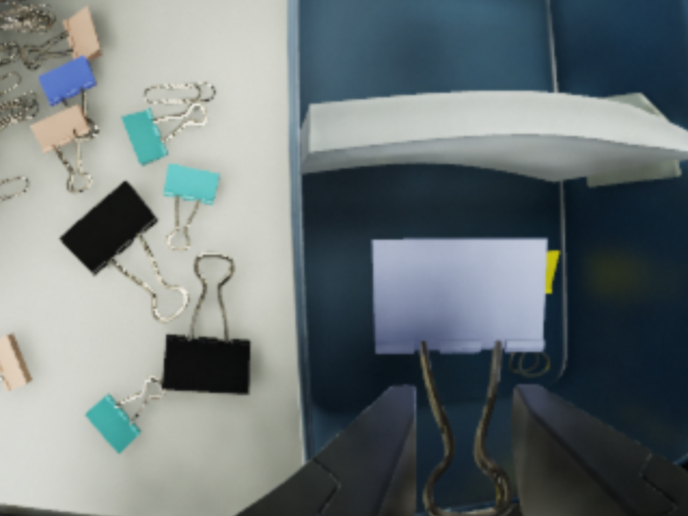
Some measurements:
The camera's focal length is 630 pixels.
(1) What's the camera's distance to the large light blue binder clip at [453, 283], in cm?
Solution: 11.5
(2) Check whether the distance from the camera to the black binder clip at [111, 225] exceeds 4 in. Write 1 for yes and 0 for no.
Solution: 1
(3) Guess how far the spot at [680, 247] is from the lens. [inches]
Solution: 7.5
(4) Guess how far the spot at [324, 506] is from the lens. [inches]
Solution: 2.4
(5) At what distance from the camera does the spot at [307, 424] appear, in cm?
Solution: 14.9
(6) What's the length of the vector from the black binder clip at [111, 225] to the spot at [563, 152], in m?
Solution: 0.165
